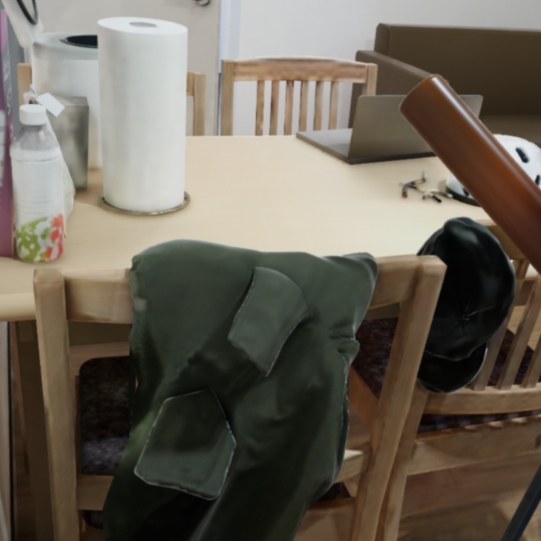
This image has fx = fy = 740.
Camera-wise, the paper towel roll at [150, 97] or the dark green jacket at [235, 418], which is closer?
dark green jacket
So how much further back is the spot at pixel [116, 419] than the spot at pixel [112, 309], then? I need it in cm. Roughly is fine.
43
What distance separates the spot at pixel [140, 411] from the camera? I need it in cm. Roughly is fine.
81
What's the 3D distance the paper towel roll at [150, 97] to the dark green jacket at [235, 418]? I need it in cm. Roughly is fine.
58
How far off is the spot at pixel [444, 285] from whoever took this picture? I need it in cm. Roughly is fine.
100
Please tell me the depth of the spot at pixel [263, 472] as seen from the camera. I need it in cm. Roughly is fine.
81
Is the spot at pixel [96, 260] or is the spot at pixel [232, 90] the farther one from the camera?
spot at pixel [232, 90]
